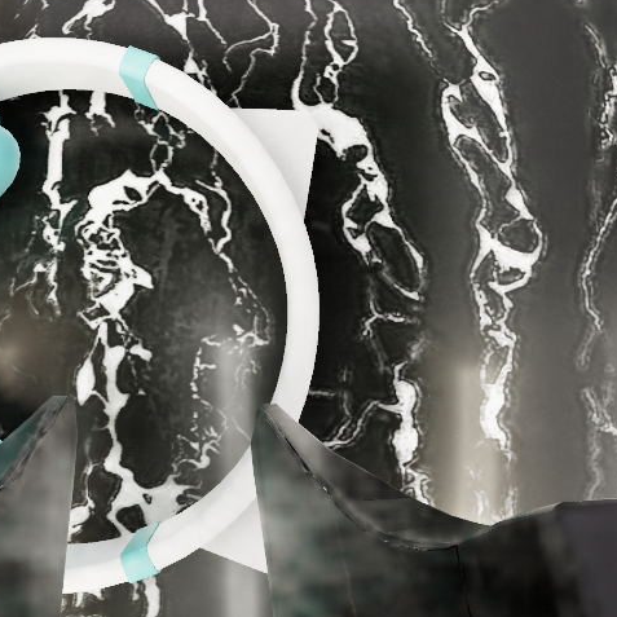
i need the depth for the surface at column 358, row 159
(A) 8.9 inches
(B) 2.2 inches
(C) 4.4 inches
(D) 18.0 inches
(A)

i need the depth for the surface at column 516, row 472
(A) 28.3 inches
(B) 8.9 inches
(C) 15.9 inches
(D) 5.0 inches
(B)

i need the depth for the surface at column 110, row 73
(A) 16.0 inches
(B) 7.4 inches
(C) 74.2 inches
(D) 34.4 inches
(B)

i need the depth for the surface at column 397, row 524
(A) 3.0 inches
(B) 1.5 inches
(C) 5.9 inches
(A)

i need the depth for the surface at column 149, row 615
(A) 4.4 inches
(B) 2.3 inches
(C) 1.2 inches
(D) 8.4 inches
(D)

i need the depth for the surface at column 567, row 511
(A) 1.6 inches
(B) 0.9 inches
(A)

